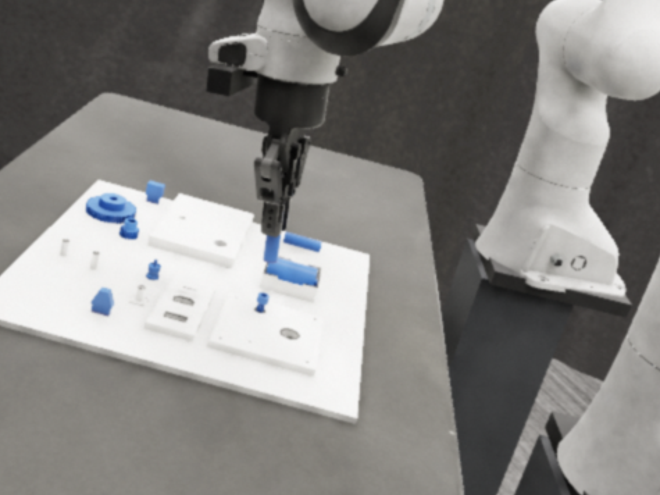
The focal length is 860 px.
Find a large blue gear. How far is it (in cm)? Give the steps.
Location: (100, 209)
Edges: (85, 208), (135, 208)
Apparent size = 135 - 85 = 50 px
True size: about 6.3 cm
Depth = focal length * true size / apparent size = 860 * 6.3 / 50 = 108.4 cm
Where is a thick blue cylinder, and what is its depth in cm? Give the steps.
Location: (284, 274)
Edges: (268, 265), (315, 278)
Apparent size = sqrt((315 - 268)^2 + (278 - 265)^2) = 49 px
True size: about 5.7 cm
Depth = focal length * true size / apparent size = 860 * 5.7 / 49 = 100.0 cm
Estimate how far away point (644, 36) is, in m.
1.061
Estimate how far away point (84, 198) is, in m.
1.111
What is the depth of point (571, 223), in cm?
120.9
